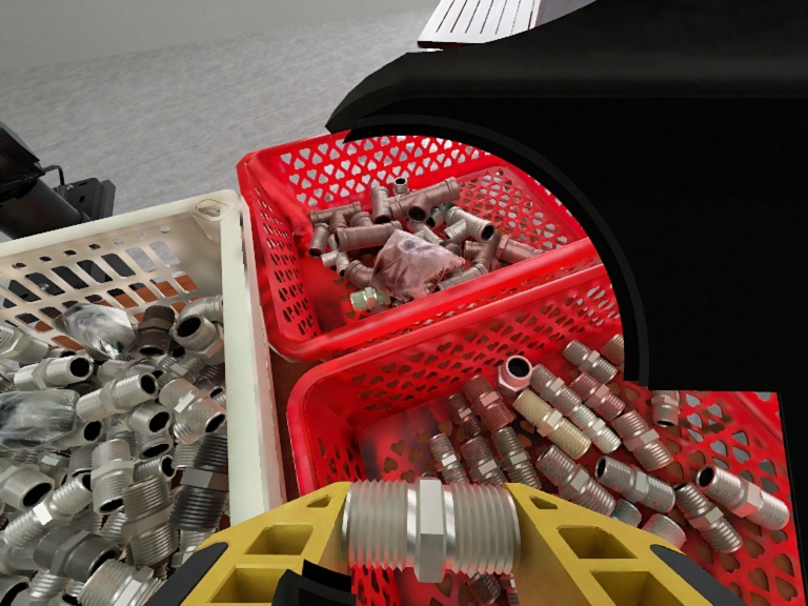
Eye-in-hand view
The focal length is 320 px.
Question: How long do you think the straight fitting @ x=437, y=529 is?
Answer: Along its longest axis, the straight fitting @ x=437, y=529 measures 4.2 centimetres.

